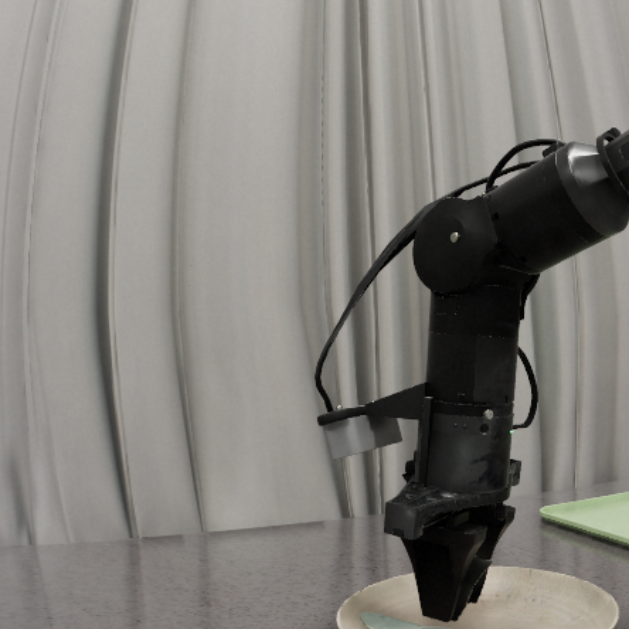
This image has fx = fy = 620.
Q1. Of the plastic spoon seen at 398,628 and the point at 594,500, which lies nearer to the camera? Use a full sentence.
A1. Of the plastic spoon seen at 398,628 and the point at 594,500, the camera is closer to the plastic spoon seen at 398,628.

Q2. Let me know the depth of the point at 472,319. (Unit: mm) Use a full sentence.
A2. From the viewpoint of this photo, the point at 472,319 is 350 mm away.

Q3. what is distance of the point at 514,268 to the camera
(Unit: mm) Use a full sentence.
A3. Along the camera's viewing axis, the point at 514,268 is 340 mm out.

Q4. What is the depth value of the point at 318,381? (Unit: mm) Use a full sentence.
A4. The point at 318,381 has a depth from the camera of 377 mm.

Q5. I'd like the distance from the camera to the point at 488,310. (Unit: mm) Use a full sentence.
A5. The point at 488,310 sits 349 mm from the camera.

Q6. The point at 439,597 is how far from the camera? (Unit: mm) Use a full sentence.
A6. The picture puts the point at 439,597 at a depth of 351 mm.

